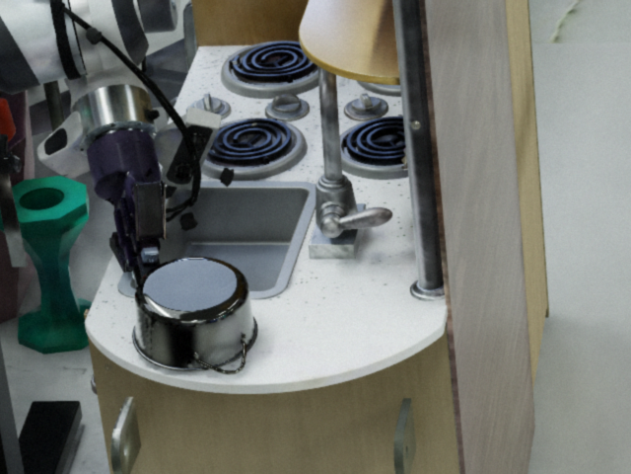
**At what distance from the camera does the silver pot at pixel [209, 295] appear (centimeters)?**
292 cm

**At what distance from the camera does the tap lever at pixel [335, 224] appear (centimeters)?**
306 cm

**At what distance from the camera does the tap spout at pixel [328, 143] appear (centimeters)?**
307 cm

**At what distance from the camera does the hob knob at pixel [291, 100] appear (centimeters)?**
340 cm

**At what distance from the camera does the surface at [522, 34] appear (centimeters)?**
372 cm

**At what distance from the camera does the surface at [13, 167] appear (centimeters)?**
321 cm

